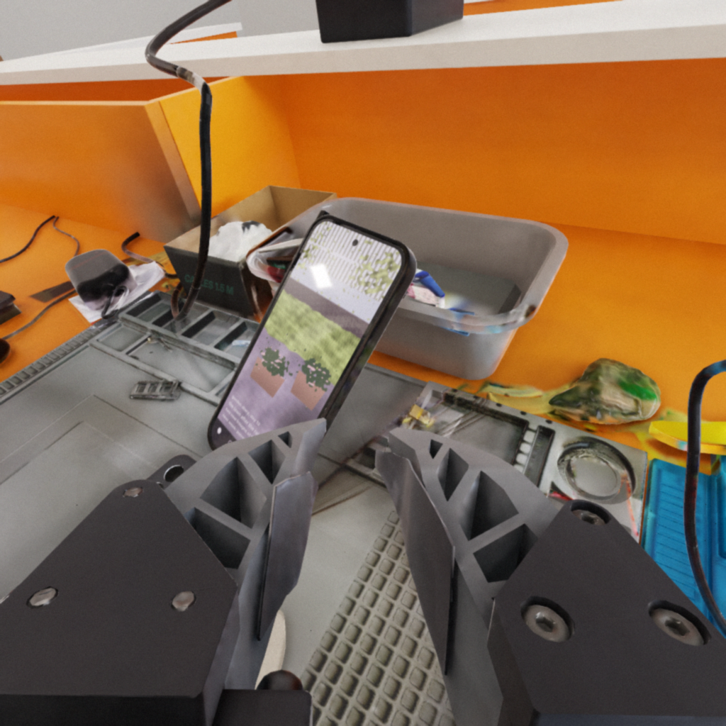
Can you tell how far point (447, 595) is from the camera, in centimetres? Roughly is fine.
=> 6 centimetres.
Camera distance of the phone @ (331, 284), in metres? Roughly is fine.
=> 0.22 metres.
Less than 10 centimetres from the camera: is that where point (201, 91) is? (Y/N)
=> N.
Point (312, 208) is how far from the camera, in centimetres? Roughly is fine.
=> 37 centimetres.
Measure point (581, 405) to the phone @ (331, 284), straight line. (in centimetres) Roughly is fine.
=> 17 centimetres.
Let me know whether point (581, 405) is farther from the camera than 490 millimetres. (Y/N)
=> N.
